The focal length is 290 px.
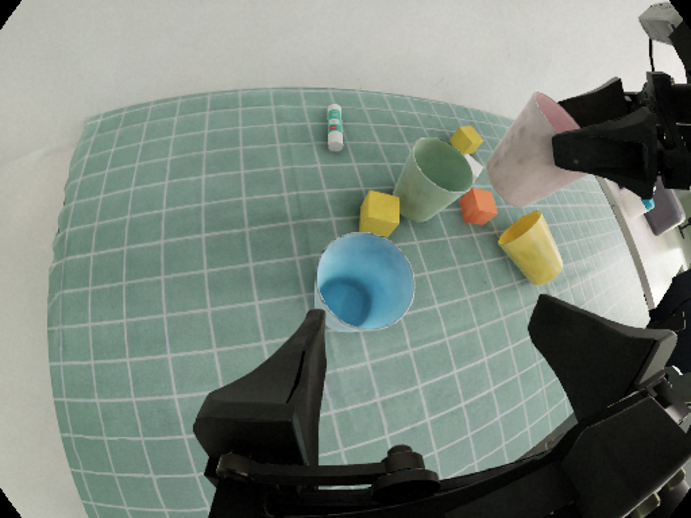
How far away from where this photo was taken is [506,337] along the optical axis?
12.34 inches

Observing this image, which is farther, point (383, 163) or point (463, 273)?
point (383, 163)

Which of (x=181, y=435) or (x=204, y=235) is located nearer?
(x=181, y=435)

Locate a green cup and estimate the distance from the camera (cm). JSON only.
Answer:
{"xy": [433, 192], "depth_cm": 26.9}

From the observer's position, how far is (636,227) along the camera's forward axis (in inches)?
26.11

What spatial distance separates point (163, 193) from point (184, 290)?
0.12m

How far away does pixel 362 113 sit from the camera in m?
0.40

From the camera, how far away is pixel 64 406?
0.535 feet

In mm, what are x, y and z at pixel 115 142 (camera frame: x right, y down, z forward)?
(-323, -164, 285)

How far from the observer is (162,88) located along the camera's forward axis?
318mm

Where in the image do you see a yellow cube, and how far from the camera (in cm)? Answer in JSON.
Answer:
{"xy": [383, 223], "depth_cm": 29.5}

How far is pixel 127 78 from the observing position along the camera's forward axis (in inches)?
10.80

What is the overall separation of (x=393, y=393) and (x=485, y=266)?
202mm

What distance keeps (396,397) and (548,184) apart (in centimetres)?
23.6

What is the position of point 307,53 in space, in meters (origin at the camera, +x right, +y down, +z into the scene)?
(-0.057, -0.303, 0.342)

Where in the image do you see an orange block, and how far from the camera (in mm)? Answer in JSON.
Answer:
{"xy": [483, 208], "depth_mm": 335}

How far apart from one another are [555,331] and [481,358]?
0.22m

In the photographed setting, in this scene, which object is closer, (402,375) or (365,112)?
(402,375)

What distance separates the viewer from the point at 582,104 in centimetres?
15.6

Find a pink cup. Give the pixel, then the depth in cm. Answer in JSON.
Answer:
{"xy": [533, 163], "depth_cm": 16.9}

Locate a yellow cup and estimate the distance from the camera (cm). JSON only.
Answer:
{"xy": [533, 242], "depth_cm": 30.4}

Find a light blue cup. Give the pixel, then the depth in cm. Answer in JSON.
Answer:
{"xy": [356, 300], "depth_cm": 28.4}

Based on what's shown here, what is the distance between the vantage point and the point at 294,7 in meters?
0.27
